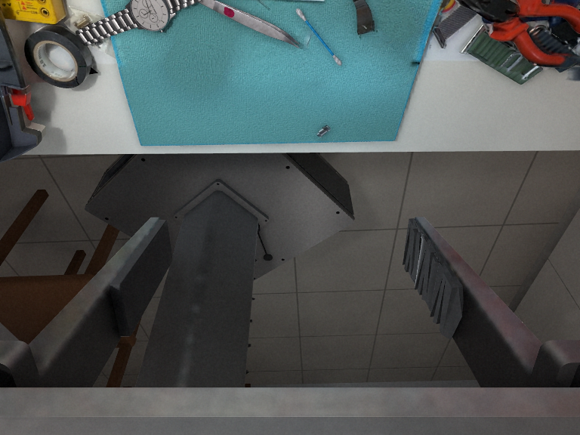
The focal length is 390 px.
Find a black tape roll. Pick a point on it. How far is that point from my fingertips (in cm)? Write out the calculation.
Where the fingertips would meet: pixel (287, 240), depth: about 15.8 cm
Black tape roll: pixel (47, 36), depth: about 39.6 cm
Forward = object depth - fingertip depth = 39.6 - 15.8 = 23.8 cm
Right of the fingertips: about -24.8 cm
Down from the fingertips: about -19.5 cm
Straight-line distance = sqrt(forward^2 + right^2 + down^2) = sqrt(23.8^2 + (-24.8)^2 + (-19.5)^2) = 39.5 cm
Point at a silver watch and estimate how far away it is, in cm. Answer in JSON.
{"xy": [157, 10], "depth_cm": 38.7}
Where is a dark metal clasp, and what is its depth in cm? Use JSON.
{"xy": [368, 25], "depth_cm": 40.0}
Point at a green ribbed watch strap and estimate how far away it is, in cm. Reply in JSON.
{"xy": [485, 47], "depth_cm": 42.2}
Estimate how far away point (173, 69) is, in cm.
43.5
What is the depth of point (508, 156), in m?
1.416
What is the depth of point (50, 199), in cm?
155.5
